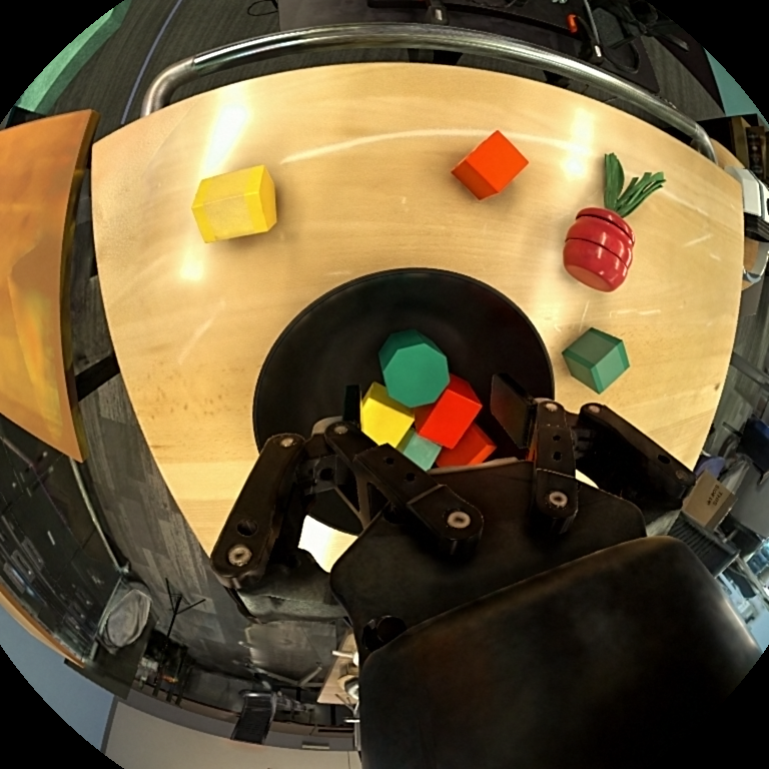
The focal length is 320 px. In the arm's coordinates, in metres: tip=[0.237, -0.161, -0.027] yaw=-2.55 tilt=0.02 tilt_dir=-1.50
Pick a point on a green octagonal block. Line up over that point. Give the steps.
Green octagonal block: pixel (419, 363)
Where the gripper would land: (418, 379)
Gap right in the picture: about 0.000 m
Gap up in the picture: about 0.009 m
Picture right, in the arm's axes = (cos(yaw), sin(yaw)) = (cos(-2.55), sin(-2.55)) = (-0.830, -0.558)
Picture up, in the arm's axes = (-sin(yaw), cos(yaw)) = (0.558, -0.830)
Move = gap right * picture right + gap up * picture up = 0.000 * (-0.830, -0.558) + 0.009 * (0.558, -0.830) = (0.005, -0.007) m
New position = tip + move = (0.237, -0.161) + (0.005, -0.007) = (0.242, -0.168) m
Distance to move = sqrt(0.005^2 + (-0.007)^2) = 0.009 m
Lined up already (within 0.02 m)? 0.009 < 0.02, so yes
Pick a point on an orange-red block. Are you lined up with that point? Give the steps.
Orange-red block: pixel (440, 414)
Where the gripper would land: (418, 379)
Gap right in the picture: about 0.013 m
Gap up in the picture: about -0.023 m
Picture right, in the arm's axes = (cos(yaw), sin(yaw)) = (cos(-2.55), sin(-2.55)) = (-0.830, -0.558)
Picture up, in the arm's axes = (-sin(yaw), cos(yaw)) = (0.558, -0.830)
Move = gap right * picture right + gap up * picture up = 0.013 * (-0.830, -0.558) + (-0.023) * (0.558, -0.830) = (-0.024, 0.012) m
New position = tip + move = (0.237, -0.161) + (-0.024, 0.012) = (0.213, -0.149) m
Distance to move = sqrt((-0.024)^2 + 0.012^2) = 0.027 m
Lined up (within 0.02 m)? 0.027 >= 0.02, so no
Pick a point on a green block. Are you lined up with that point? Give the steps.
Green block: pixel (595, 368)
Where the gripper would land: (418, 379)
Gap right in the picture: about 0.131 m
Gap up in the picture: about -0.002 m
Picture right, in the arm's axes = (cos(yaw), sin(yaw)) = (cos(-2.55), sin(-2.55)) = (-0.830, -0.558)
Picture up, in the arm's axes = (-sin(yaw), cos(yaw)) = (0.558, -0.830)
Move = gap right * picture right + gap up * picture up = 0.131 * (-0.830, -0.558) + (-0.002) * (0.558, -0.830) = (-0.110, -0.071) m
New position = tip + move = (0.237, -0.161) + (-0.110, -0.071) = (0.127, -0.232) m
Distance to move = sqrt((-0.110)^2 + (-0.071)^2) = 0.131 m
Lined up (within 0.02 m)? 0.131 >= 0.02, so no
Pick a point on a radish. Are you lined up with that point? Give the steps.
Radish: pixel (605, 267)
Where the gripper would land: (418, 379)
Gap right in the picture: about 0.122 m
Gap up in the picture: about 0.069 m
Picture right, in the arm's axes = (cos(yaw), sin(yaw)) = (cos(-2.55), sin(-2.55)) = (-0.830, -0.558)
Picture up, in the arm's axes = (-sin(yaw), cos(yaw)) = (0.558, -0.830)
Move = gap right * picture right + gap up * picture up = 0.122 * (-0.830, -0.558) + 0.069 * (0.558, -0.830) = (-0.063, -0.125) m
New position = tip + move = (0.237, -0.161) + (-0.063, -0.125) = (0.174, -0.286) m
Distance to move = sqrt((-0.063)^2 + (-0.125)^2) = 0.140 m
Lined up (within 0.02 m)? 0.140 >= 0.02, so no
